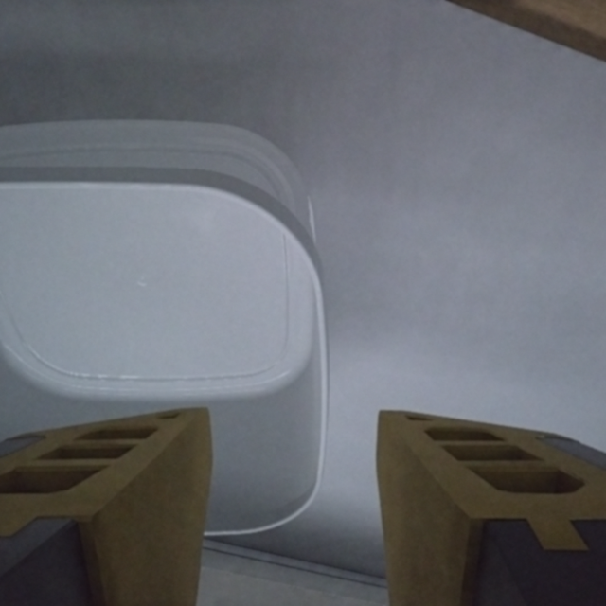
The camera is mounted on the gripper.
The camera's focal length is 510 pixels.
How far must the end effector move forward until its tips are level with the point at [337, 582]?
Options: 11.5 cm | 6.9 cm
11.5 cm

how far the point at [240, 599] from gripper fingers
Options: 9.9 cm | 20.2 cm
20.2 cm

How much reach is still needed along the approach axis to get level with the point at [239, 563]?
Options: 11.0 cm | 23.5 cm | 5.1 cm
11.0 cm

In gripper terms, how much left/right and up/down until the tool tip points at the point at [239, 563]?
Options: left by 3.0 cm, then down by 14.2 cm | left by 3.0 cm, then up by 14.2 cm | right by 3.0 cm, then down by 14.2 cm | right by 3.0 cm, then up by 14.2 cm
left by 3.0 cm, then down by 14.2 cm

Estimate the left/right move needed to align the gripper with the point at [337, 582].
right by 2.0 cm

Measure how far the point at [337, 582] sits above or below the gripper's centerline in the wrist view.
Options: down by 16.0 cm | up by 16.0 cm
down by 16.0 cm

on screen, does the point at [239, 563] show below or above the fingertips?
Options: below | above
below

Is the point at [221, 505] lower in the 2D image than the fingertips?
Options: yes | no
yes

